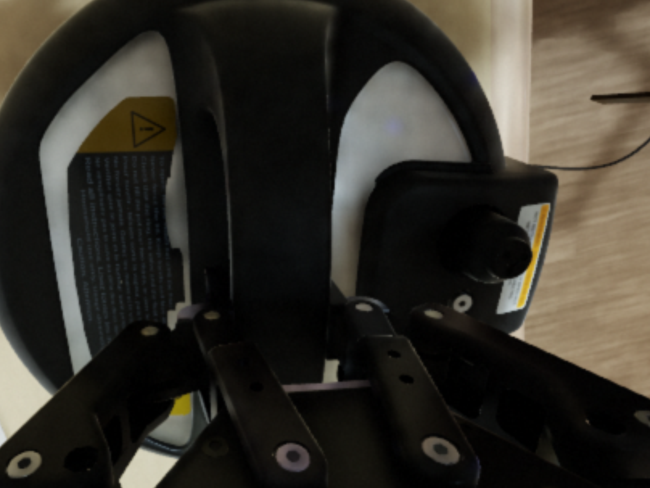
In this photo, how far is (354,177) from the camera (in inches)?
7.31

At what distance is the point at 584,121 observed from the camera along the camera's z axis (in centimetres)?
121.6

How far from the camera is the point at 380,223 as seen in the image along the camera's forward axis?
18.6 cm

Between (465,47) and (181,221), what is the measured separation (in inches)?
7.80

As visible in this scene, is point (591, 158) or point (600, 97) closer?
point (600, 97)

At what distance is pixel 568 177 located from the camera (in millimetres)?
1256

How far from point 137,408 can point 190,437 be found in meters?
0.113

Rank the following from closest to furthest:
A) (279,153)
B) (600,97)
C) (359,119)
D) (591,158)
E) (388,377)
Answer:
(388,377) < (279,153) < (359,119) < (600,97) < (591,158)

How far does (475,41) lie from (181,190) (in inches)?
7.82

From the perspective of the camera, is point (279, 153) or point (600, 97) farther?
point (600, 97)

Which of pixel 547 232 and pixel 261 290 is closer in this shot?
pixel 261 290

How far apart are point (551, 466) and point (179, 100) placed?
0.146m

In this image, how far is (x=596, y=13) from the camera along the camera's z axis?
113.2 cm

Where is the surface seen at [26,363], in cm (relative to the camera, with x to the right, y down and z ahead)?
(-14.6, 5.9, 17.3)

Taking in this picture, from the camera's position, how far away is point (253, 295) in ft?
0.430

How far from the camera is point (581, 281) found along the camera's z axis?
4.533ft

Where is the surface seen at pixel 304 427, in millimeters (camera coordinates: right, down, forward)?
(-5, 33, 78)

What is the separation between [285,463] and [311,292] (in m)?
0.071

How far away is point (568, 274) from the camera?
136.1 cm

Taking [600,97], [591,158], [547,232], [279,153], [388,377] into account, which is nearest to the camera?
[388,377]

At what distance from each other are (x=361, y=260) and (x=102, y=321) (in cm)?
12.1

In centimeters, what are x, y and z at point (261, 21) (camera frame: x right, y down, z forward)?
(-2.3, -7.4, 13.7)

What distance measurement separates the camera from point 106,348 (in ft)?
0.316
